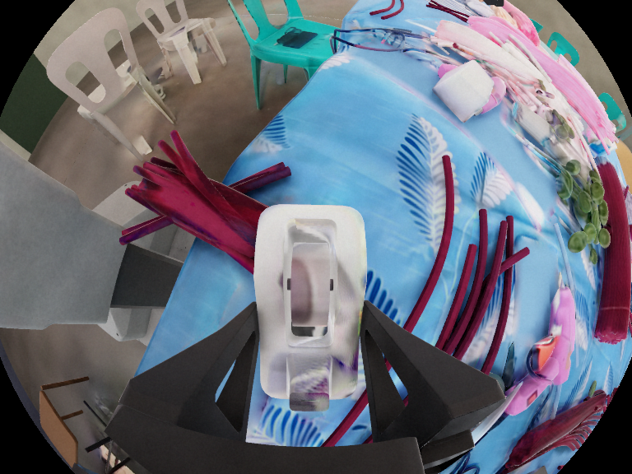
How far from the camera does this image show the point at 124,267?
30.2 cm

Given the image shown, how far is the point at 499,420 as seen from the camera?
0.108 metres

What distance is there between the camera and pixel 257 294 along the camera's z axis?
0.327 ft

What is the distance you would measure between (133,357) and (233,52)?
2.024 m

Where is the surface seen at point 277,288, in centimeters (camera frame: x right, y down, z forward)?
(-1.6, 2.2, 9.8)

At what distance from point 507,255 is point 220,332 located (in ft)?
0.710

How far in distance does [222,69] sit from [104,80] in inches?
34.62

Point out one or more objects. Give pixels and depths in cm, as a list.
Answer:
- maroon pipe cleaners (494, 342): 12.3 cm
- teal chair (320, 49): 71.0 cm
- white tape dispenser (319, 341): 11.4 cm

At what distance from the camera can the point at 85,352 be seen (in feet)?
2.326

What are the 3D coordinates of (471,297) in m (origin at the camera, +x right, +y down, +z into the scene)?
(0.113, 0.044, 0.140)

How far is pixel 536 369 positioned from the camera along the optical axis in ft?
0.381

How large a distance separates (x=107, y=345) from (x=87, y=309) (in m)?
0.990

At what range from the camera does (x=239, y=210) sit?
138mm

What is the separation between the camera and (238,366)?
8.9 cm

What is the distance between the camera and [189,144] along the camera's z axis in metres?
1.031

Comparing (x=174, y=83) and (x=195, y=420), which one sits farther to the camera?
(x=174, y=83)

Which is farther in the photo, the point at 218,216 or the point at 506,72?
the point at 506,72

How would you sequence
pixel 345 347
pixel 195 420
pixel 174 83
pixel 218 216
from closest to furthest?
pixel 195 420
pixel 345 347
pixel 218 216
pixel 174 83
